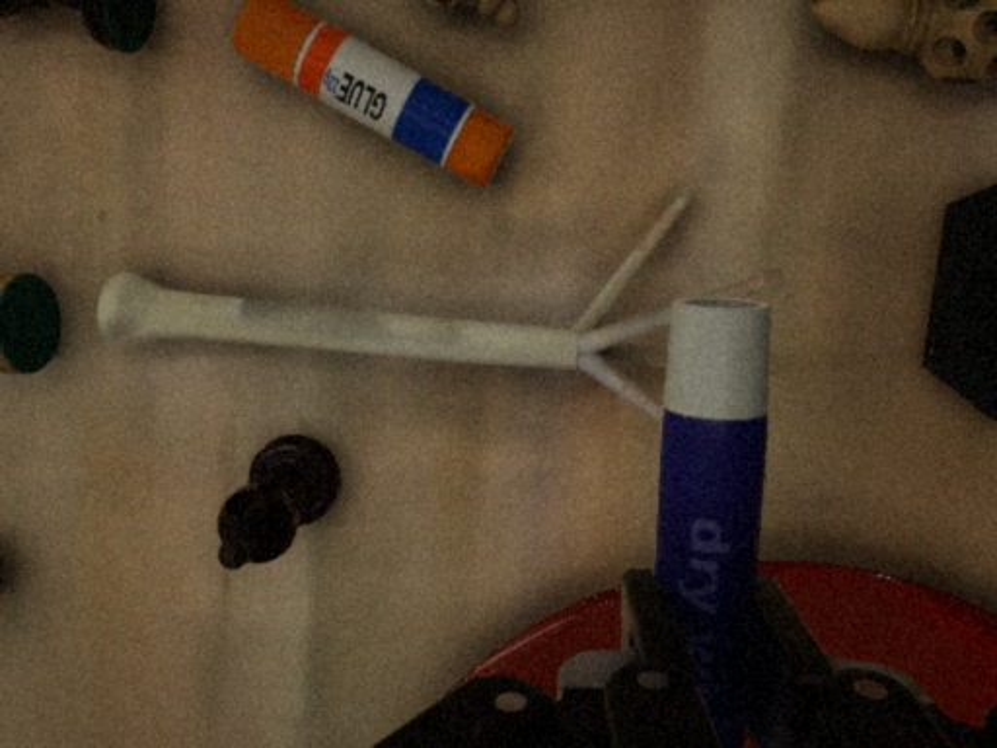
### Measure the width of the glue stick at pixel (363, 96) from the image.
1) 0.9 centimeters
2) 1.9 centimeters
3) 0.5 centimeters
2)

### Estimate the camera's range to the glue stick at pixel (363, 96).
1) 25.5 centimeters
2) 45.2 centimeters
1)

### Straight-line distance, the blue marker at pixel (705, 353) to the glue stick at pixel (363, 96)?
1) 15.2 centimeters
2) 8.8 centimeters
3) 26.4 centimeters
1)

